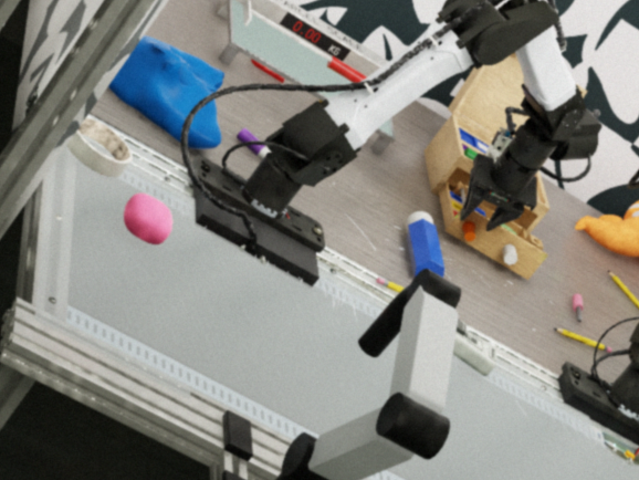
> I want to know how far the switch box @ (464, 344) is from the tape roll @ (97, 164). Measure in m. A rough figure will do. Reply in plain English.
roughly 0.6 m
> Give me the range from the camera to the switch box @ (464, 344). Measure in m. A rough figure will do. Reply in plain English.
Depth: 2.9 m.
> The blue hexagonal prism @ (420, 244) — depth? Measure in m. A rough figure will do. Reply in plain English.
Maybe 3.0 m.
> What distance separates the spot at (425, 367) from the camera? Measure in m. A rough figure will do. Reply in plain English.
It's 2.1 m away.
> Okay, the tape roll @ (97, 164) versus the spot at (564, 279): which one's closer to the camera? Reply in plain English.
That's the tape roll @ (97, 164).
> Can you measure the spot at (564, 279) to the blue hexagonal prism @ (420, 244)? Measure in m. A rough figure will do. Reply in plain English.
0.4 m
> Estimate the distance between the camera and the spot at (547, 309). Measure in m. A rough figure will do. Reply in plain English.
About 3.2 m.
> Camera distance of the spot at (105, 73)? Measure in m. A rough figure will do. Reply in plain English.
Somewhere near 2.5 m.
